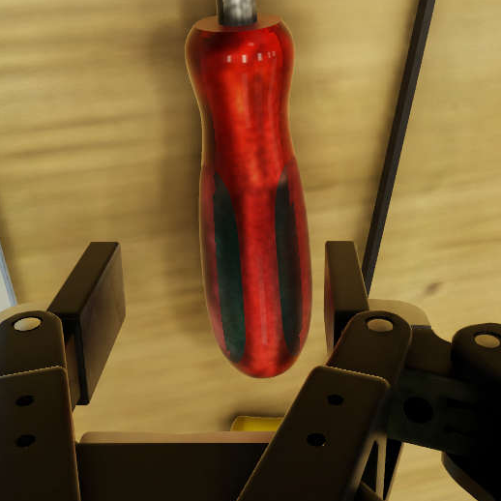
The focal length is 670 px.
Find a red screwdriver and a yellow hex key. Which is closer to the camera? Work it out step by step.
Red screwdriver: pixel (247, 159), depth: about 17.8 cm
Yellow hex key: pixel (373, 250), depth: about 22.9 cm
Depths: 17.8 < 22.9
Answer: red screwdriver
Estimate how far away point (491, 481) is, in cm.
11.6
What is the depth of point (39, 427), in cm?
9.0
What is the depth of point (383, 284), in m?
0.25
